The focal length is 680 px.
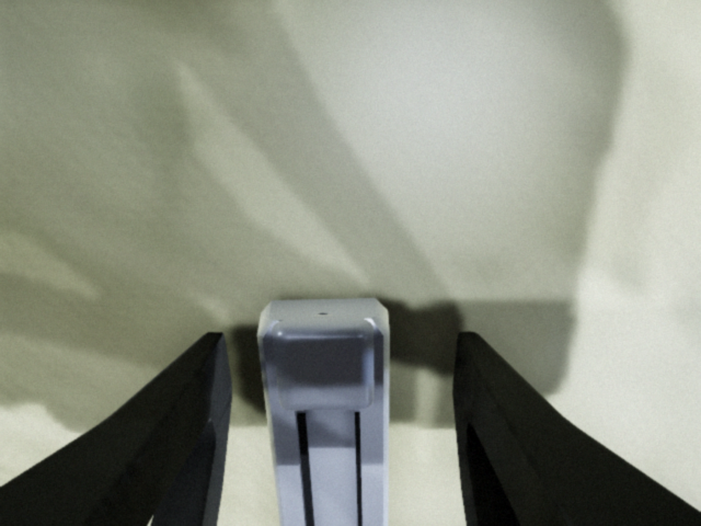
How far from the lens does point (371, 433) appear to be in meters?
0.118

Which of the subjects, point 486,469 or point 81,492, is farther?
point 486,469

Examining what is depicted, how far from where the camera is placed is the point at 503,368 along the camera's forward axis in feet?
0.313

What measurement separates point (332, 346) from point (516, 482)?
0.124ft

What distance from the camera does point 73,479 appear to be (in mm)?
68

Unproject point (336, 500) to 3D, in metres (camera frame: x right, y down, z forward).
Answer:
(-0.003, 0.046, 0.132)

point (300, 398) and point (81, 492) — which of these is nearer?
point (81, 492)

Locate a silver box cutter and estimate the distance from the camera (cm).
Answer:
(337,473), 12.8 cm

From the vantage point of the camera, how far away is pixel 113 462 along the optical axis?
7.1 cm

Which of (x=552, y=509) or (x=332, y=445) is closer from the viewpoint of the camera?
(x=552, y=509)

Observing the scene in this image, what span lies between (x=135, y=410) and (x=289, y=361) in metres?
0.029

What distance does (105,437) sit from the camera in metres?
0.077

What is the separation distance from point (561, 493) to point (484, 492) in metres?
0.038

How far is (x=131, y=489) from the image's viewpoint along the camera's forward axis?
7.1cm

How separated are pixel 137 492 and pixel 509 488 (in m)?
0.042

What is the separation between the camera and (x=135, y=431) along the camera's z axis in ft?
0.256

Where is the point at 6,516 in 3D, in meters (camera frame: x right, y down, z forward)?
(-0.031, 0.023, 0.062)

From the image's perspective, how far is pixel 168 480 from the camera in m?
0.083
